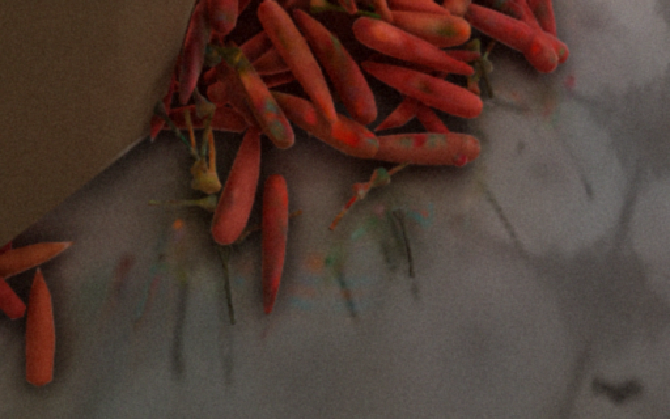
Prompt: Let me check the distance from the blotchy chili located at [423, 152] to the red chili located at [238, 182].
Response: approximately 7.8 cm

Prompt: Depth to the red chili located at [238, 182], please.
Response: approximately 34.2 cm

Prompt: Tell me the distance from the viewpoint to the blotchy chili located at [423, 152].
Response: approximately 35.8 cm

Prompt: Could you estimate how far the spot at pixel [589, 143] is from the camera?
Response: approximately 38.3 cm

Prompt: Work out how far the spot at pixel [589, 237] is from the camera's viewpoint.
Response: approximately 36.5 cm

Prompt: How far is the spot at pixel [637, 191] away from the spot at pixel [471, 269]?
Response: approximately 8.6 cm

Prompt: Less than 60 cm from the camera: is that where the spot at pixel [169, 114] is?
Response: yes

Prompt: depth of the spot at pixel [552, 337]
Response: approximately 34.6 cm

